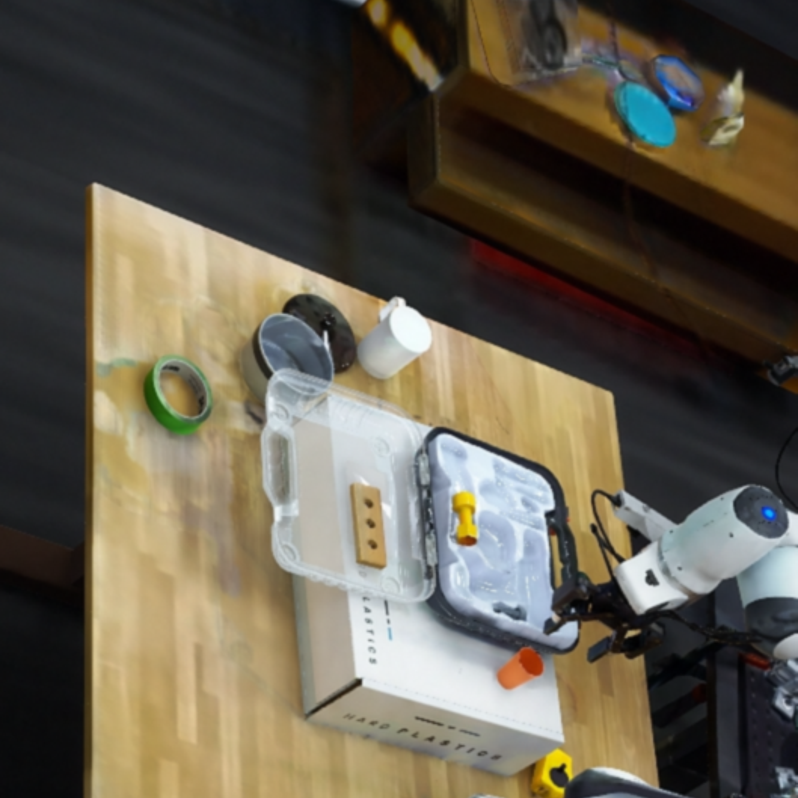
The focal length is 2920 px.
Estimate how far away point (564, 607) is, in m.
3.56
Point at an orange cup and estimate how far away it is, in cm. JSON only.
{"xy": [518, 675], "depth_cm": 365.2}
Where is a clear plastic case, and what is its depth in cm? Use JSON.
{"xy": [322, 474], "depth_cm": 367.8}
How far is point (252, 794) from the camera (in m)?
3.50
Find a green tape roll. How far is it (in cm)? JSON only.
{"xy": [192, 426], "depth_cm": 372.1}
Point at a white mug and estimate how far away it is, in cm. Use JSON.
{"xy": [405, 340], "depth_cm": 395.6}
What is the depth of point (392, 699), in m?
3.57
